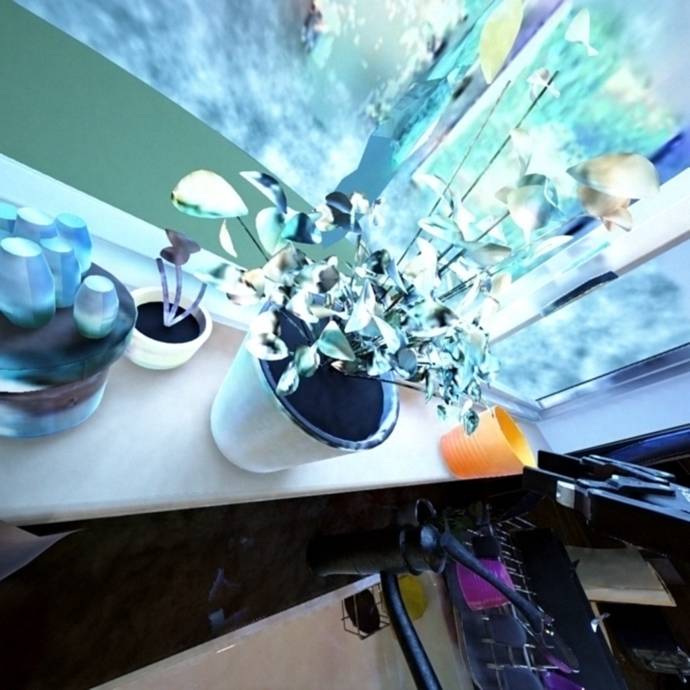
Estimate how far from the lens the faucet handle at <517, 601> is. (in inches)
9.5 inches.
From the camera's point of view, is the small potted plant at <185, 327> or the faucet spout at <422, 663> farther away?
The faucet spout.
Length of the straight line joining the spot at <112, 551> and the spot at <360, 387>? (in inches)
14.4 inches.
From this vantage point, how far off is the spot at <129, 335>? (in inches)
3.5 inches.
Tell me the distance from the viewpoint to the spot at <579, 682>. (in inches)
21.4 inches.
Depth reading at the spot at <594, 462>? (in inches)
10.3 inches.
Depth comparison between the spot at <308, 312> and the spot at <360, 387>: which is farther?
The spot at <360, 387>.
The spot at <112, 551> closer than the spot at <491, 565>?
Yes.
